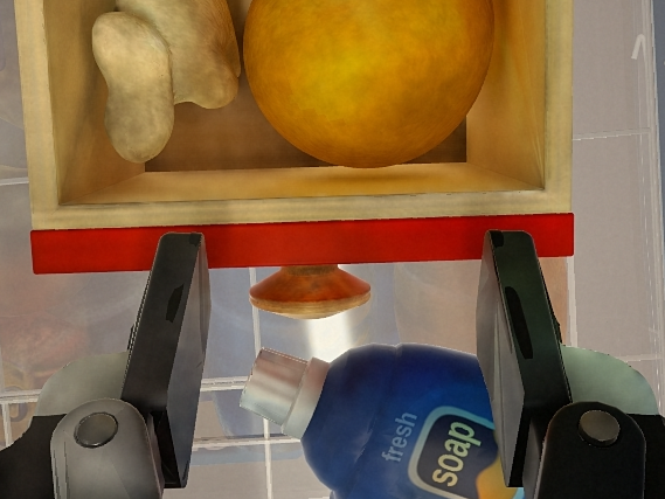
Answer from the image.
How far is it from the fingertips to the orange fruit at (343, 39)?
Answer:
6.3cm
